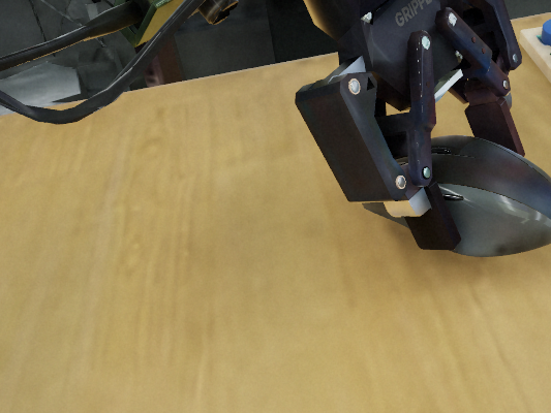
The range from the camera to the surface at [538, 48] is 0.48 m.
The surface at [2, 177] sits 0.48 m from the camera.
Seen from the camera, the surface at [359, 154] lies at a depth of 0.25 m.
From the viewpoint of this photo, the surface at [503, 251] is 0.29 m away.
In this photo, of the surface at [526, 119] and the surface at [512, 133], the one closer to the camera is the surface at [512, 133].
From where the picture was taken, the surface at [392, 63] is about 0.26 m away.
